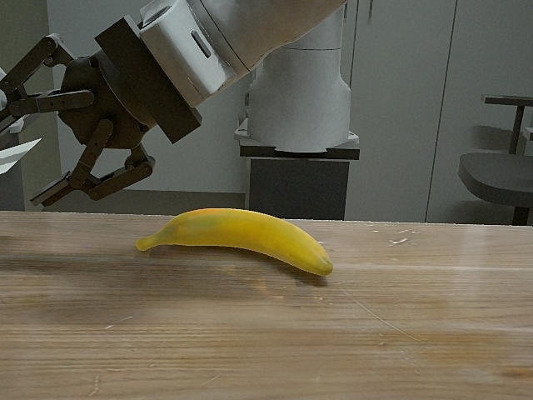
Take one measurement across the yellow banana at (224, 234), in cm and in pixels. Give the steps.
True size ~ 14.7 cm
Opposite edges: (164, 226), (323, 248)
Size in pixels = sqrt((323 - 164)**2 + (248 - 226)**2) = 161 px
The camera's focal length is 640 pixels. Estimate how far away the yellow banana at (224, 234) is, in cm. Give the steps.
Depth = focal length * true size / size in pixels = 640 * 14.7 / 161 = 58.4 cm
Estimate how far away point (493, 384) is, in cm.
42.0
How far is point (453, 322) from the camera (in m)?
0.492
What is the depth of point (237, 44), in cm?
47.8
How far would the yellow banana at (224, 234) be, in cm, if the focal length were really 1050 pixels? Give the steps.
Depth = focal length * true size / size in pixels = 1050 * 14.7 / 161 = 95.9 cm
